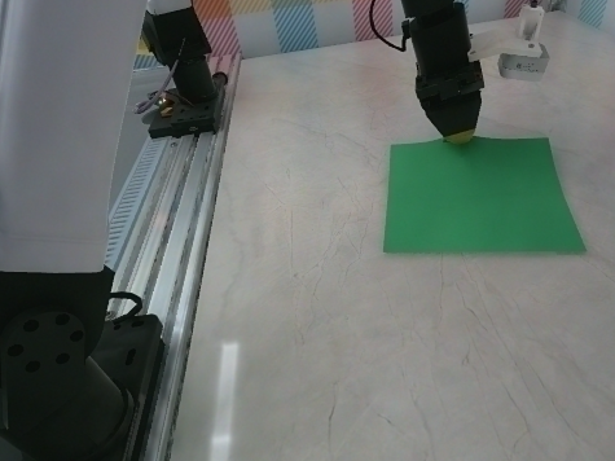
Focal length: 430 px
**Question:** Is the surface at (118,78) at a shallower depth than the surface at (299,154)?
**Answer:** Yes.

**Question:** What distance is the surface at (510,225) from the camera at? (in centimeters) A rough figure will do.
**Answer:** 42

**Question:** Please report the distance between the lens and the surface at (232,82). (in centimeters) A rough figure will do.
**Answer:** 90

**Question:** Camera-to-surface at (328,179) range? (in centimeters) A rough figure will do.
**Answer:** 56

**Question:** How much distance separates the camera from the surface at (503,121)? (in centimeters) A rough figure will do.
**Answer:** 60

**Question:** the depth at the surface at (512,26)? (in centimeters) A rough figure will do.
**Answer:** 92

